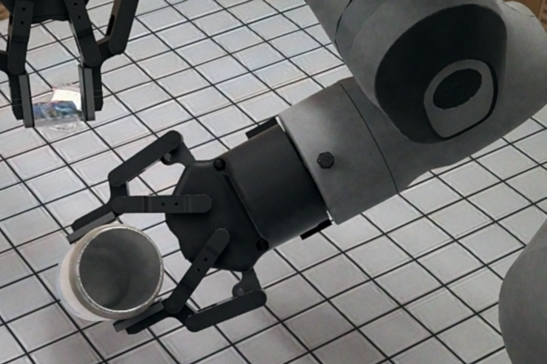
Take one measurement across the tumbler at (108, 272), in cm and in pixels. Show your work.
Physical size ≈ 6.3 cm
Edge pixels: (79, 239), (142, 312)
Size in pixels = sqrt((142 - 79)^2 + (312 - 239)^2) = 96 px
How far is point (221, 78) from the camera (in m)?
1.222
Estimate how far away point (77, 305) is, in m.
0.818
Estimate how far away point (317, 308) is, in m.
0.970
